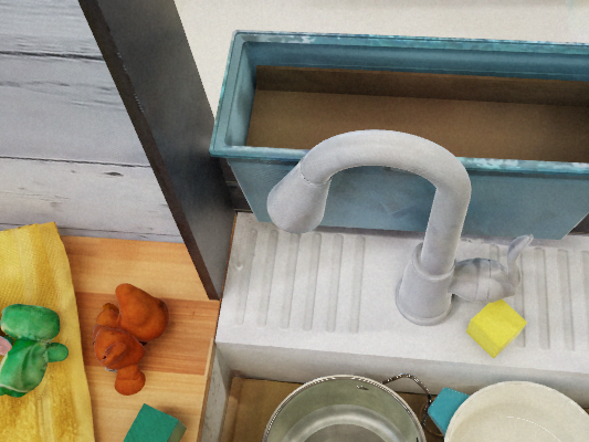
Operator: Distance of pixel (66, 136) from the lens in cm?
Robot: 46.5 centimeters
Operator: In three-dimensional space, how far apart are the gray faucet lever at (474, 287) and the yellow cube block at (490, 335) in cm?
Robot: 4.1 centimeters
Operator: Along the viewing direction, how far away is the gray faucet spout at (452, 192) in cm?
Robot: 38.4 centimeters
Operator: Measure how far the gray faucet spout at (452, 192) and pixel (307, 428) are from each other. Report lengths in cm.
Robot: 30.9 centimeters
